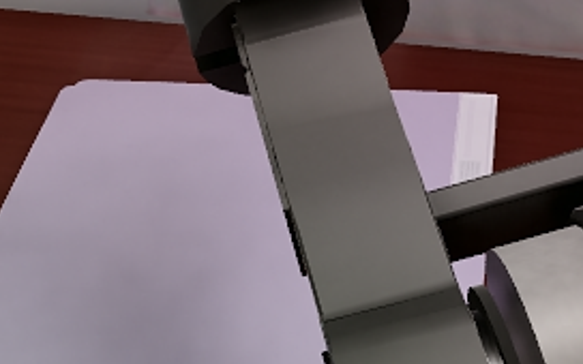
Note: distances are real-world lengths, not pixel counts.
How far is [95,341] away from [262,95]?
1.117 feet

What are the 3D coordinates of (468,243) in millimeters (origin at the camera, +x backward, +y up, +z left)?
(-363, -15, -44)

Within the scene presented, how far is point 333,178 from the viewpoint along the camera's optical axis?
0.34 m

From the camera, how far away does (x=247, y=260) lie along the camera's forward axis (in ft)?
2.36

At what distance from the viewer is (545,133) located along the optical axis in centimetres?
82.7

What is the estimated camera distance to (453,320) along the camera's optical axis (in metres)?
0.32

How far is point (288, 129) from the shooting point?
0.36m

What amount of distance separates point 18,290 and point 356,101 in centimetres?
38.6

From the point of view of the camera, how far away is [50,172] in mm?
779

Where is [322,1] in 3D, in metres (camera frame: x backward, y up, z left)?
(-0.370, 0.046, -0.008)

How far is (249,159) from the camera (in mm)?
783

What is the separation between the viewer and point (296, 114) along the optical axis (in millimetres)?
358

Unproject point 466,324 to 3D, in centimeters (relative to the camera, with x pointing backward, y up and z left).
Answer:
(-31.4, -3.1, -3.8)

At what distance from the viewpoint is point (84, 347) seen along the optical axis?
0.67 metres

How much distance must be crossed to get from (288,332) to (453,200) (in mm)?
341
